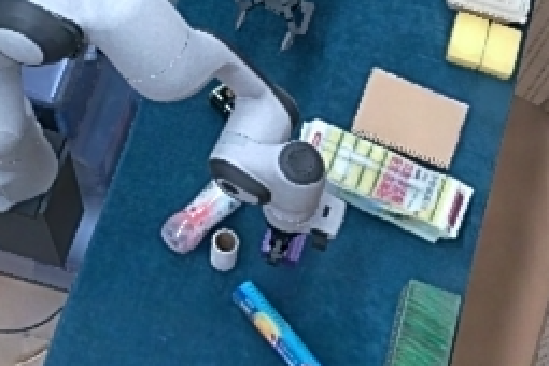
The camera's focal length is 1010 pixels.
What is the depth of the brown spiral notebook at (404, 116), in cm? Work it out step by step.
Actual size ≈ 20.7 cm
Opposite edges: (361, 100), (458, 137)
Size in the image = √((458 - 361)² + (137 - 100)²) = 104 px
Distance = focal length × actual size / size in the image = 1010 × 20.7 / 104 = 201.0 cm
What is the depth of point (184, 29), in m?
1.328
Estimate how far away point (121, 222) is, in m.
1.889
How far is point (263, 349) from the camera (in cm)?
186.2
